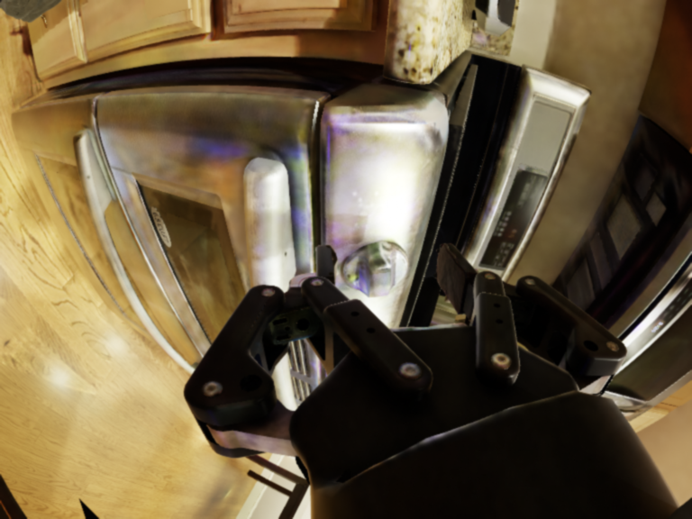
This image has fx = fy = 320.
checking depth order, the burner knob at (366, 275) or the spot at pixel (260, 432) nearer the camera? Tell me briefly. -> The spot at pixel (260, 432) is closer.
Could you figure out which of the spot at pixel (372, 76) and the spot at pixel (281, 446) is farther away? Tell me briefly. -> The spot at pixel (372, 76), it's more distant.
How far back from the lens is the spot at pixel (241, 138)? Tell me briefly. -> 0.201 m, roughly.
